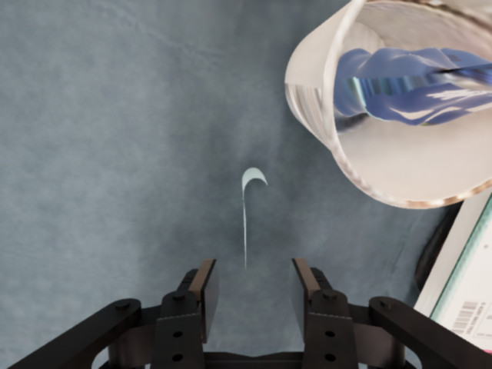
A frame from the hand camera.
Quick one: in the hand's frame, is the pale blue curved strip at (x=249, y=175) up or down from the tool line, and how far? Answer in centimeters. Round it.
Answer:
up 5
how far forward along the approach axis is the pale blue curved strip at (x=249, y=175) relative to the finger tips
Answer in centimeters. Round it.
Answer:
2
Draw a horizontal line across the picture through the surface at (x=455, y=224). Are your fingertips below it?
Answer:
Yes.
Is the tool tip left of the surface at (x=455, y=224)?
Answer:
Yes.
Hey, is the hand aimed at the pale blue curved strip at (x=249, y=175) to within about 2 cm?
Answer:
No.
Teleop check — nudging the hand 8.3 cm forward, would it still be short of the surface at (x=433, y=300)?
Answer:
No.
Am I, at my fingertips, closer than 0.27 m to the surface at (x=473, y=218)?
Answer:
Yes.
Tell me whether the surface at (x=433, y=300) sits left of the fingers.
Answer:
No.
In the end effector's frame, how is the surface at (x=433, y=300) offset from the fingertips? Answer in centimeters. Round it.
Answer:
right 12, down 4, forward 5
